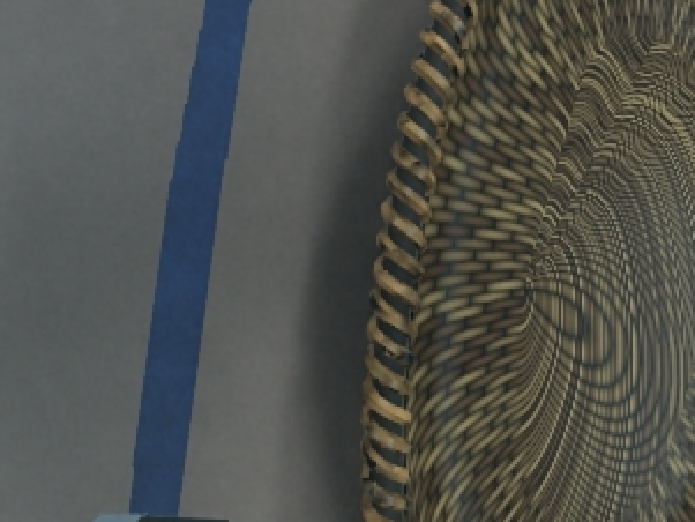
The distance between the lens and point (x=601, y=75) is twenty-one centimetres.
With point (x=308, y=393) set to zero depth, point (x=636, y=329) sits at four centimetres.
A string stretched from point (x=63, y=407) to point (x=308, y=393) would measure six centimetres.
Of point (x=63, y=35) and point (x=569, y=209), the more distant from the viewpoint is point (x=569, y=209).
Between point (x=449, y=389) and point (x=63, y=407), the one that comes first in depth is point (x=63, y=407).
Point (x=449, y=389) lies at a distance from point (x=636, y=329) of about seven centimetres.
